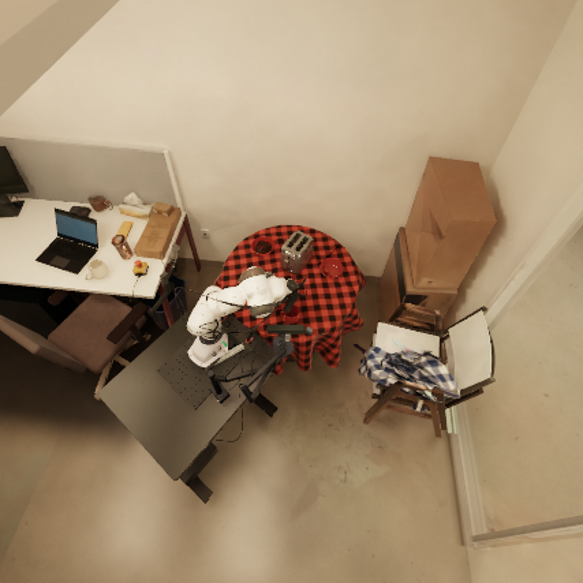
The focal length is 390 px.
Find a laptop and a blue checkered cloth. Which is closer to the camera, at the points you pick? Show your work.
Laptop: at (73, 230), depth ≈ 277.3 cm
Blue checkered cloth: at (387, 370), depth ≈ 229.7 cm
Compare the depths: 229.7 < 277.3
Closer to the camera: blue checkered cloth
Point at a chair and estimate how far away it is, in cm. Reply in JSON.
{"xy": [467, 352], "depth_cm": 227.8}
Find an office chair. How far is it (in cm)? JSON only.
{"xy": [81, 340], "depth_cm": 259.2}
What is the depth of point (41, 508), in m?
2.420
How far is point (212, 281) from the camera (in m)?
3.494
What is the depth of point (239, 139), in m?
2.486
